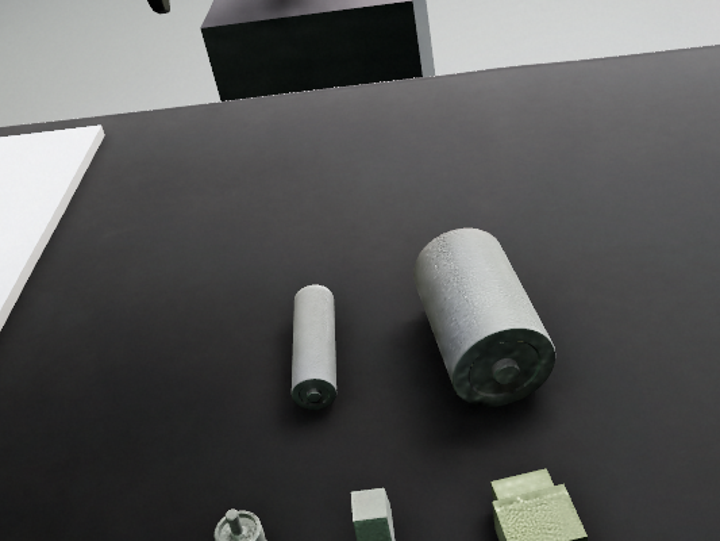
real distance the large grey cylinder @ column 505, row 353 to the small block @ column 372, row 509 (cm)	7.2
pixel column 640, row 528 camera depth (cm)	26.3
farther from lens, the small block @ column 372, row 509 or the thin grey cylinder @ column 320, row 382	thin grey cylinder
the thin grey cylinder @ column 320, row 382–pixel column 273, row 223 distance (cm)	12.0
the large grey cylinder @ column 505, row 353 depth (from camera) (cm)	29.4
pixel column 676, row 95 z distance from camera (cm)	44.4
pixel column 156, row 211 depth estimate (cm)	43.8
